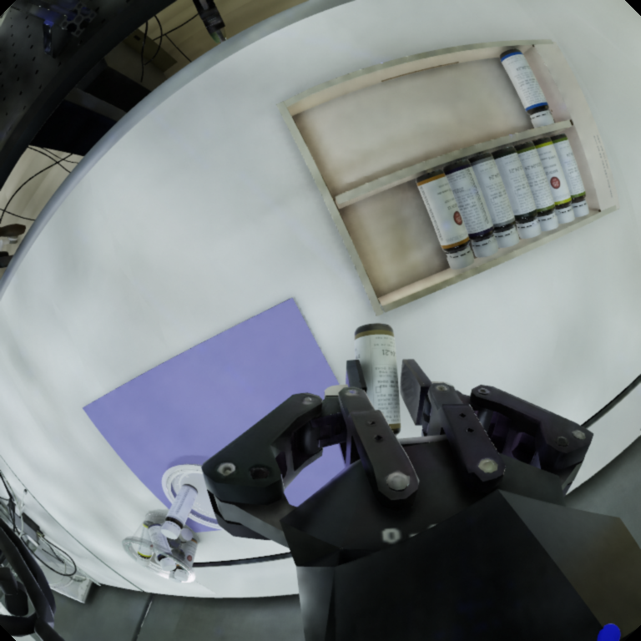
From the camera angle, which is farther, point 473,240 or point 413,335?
point 413,335

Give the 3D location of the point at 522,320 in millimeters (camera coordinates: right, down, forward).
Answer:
(198, 0, 253)

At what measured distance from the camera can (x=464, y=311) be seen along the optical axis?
25.3 centimetres

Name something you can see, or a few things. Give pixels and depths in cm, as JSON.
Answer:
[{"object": "white bottle", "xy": [566, 150], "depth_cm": 17.7}]

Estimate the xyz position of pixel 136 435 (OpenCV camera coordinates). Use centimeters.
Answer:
(-22.8, 14.2, 31.2)

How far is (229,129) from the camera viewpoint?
0.213 m

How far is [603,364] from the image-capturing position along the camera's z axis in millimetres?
265

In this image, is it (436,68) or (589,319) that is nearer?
(436,68)

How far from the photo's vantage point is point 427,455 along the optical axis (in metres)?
0.084

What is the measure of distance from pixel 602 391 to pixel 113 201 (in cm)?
61.5

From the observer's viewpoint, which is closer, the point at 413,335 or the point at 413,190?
the point at 413,190

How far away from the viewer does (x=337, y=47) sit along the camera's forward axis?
7.32 inches

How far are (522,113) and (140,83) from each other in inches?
32.54

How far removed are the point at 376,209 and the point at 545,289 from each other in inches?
7.35

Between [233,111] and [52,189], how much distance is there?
134.1 centimetres

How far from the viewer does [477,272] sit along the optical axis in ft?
0.704

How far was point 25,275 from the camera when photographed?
256mm

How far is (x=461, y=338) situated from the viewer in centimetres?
26.1
